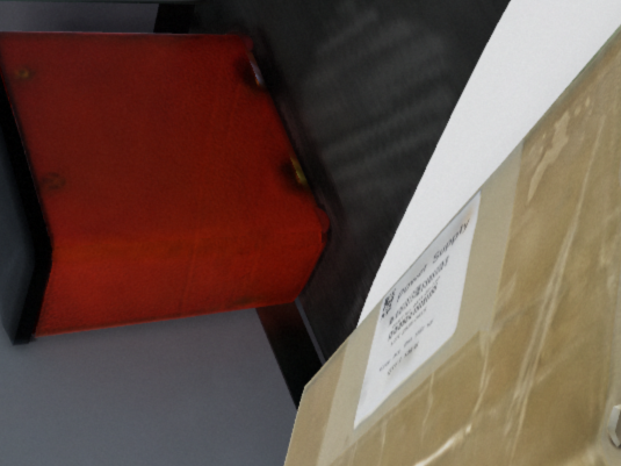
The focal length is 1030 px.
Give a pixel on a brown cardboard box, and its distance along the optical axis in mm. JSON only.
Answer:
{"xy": [591, 416], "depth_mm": 184}

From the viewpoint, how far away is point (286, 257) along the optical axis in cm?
213.8

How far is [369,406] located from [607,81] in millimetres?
136

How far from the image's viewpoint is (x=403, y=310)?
33.6 cm

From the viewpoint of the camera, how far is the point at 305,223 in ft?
7.01

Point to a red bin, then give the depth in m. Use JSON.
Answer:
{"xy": [95, 141], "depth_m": 2.076}

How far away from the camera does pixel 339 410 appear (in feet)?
1.20

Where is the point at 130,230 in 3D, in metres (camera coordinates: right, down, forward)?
(-0.337, -0.003, 1.968)

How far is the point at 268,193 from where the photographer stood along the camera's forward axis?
215.4 cm

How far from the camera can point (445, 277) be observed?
307mm

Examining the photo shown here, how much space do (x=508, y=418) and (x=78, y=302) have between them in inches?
73.63

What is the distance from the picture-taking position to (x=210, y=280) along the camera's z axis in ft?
6.93

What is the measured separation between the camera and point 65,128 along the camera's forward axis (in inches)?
81.46

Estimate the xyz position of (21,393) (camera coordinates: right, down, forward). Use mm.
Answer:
(-556, 310, 2016)
